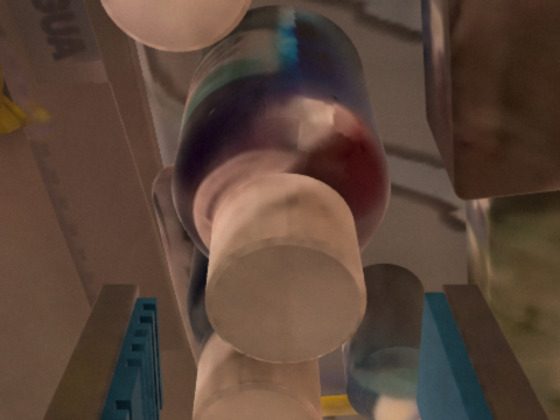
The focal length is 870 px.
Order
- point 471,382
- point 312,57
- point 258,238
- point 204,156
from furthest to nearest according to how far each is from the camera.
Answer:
point 312,57
point 204,156
point 258,238
point 471,382

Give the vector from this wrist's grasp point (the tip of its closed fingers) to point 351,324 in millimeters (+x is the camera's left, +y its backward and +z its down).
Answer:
(-11, -4, -3)

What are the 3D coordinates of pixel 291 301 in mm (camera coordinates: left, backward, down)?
(-2, -146, 15)

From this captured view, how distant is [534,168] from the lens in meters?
0.197

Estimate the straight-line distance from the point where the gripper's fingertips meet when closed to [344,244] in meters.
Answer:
0.019

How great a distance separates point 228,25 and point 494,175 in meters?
0.083

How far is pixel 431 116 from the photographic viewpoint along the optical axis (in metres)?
0.229

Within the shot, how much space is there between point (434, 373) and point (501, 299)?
10.3cm

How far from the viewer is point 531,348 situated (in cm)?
23.6

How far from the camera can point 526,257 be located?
0.726ft

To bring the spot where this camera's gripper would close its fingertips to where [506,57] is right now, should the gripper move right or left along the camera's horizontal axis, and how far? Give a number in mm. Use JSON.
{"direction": "right", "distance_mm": 46}

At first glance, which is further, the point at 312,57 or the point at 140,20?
the point at 312,57

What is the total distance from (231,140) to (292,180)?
0.017 metres

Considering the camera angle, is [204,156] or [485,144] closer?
[204,156]

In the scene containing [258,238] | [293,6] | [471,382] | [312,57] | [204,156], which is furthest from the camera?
[293,6]

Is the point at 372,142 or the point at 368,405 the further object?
the point at 368,405

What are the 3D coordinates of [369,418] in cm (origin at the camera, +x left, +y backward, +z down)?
(-2.5, -24.0, 5.7)

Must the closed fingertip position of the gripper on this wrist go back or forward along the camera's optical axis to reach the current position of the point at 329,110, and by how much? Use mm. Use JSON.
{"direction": "forward", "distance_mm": 27}

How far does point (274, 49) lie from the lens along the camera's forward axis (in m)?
0.194

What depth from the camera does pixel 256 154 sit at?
164 millimetres

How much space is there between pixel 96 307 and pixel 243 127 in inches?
1.99

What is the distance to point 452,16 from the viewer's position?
181mm

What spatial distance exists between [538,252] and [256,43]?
0.291ft

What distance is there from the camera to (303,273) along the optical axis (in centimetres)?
14.3

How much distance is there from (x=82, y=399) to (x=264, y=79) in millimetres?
88

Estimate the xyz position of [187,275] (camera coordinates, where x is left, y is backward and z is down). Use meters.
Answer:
(0.027, -0.249, 0.019)

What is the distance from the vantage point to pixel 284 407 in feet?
0.549
